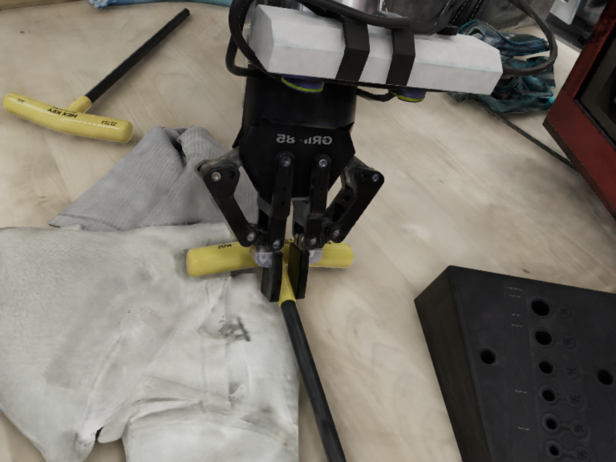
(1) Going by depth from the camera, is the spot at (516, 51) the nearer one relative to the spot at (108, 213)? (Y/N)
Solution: N.
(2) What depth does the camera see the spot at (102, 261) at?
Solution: 376mm, roughly.
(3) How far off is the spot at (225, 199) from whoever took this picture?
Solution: 354mm, roughly.
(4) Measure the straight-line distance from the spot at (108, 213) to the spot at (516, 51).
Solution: Roughly 506mm.
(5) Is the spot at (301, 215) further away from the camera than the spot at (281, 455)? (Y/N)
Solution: Y.
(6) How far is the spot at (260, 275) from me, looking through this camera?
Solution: It's about 420mm away.
